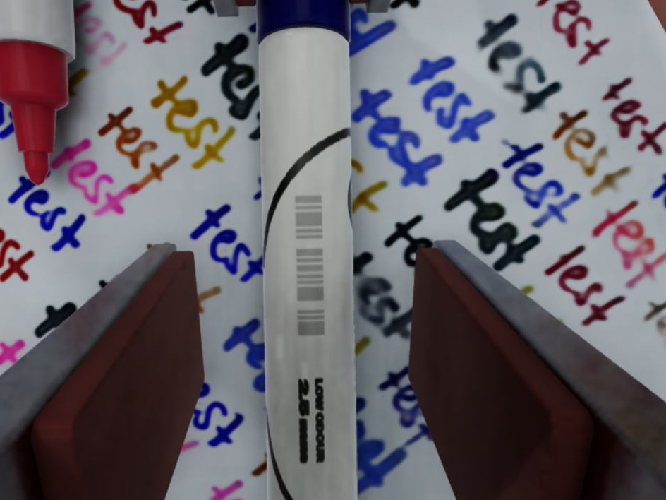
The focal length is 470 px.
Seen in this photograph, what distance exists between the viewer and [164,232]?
0.343ft

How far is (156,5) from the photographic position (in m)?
0.101

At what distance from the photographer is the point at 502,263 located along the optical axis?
0.110 m

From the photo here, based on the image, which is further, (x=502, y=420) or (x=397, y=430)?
(x=397, y=430)

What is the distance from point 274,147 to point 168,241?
0.042 m

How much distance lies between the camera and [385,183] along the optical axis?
0.352ft

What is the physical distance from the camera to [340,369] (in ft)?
0.256

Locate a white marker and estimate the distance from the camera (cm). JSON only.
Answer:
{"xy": [313, 54], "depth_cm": 7.4}

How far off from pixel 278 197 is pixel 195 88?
0.144ft

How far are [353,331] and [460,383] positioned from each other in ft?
0.096

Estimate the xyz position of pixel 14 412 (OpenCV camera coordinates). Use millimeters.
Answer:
(-23, 12, 32)

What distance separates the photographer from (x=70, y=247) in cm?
10.3

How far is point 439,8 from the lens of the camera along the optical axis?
0.105m

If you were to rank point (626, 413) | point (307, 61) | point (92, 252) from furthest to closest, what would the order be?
point (92, 252) > point (307, 61) > point (626, 413)

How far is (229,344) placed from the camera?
10.7 cm

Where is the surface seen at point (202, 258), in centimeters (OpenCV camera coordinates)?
(-3.0, 0.2, 10.6)

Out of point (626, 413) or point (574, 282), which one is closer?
point (626, 413)

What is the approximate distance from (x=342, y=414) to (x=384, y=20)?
0.083 m
